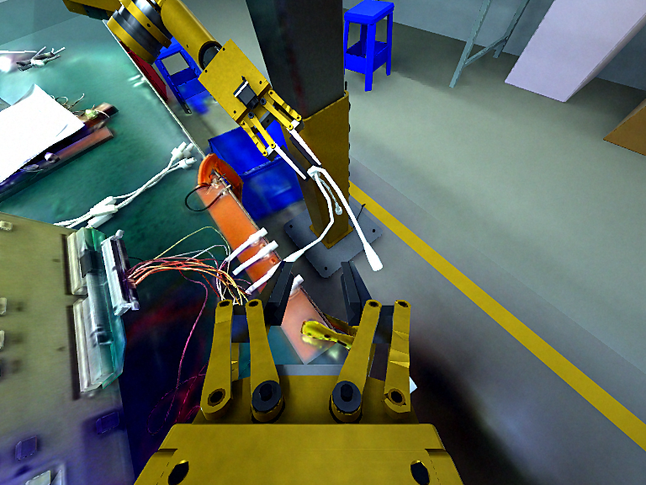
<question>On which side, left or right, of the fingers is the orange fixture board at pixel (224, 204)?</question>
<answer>left</answer>
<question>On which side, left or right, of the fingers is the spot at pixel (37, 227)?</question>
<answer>left</answer>
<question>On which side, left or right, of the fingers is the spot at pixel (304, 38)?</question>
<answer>left</answer>
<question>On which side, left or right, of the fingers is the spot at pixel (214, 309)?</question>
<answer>left</answer>
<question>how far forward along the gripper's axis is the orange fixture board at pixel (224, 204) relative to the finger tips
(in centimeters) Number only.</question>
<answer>21</answer>
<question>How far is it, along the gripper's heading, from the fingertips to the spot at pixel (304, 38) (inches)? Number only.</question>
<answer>11</answer>
